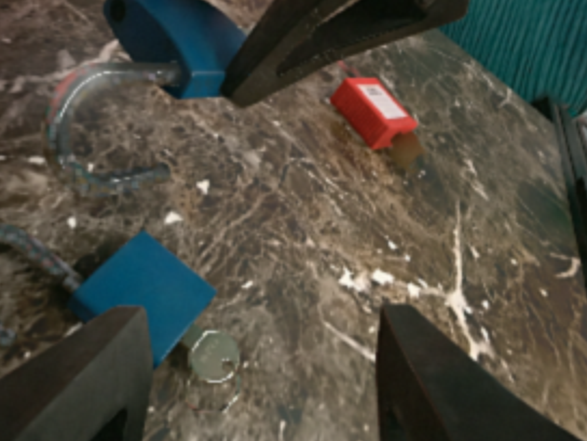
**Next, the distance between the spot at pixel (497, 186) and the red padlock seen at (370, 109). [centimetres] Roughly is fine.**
Approximately 15 centimetres.

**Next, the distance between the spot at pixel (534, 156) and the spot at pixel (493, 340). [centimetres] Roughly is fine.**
Approximately 29 centimetres.

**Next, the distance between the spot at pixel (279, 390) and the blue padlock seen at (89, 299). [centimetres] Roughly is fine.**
Approximately 8 centimetres.

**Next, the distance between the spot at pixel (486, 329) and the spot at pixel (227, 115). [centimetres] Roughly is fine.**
Approximately 18 centimetres.

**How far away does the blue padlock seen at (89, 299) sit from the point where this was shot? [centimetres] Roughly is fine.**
Depth: 18 centimetres.

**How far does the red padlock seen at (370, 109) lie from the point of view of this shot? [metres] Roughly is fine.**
The camera is 0.36 metres from the red padlock seen at (370, 109).

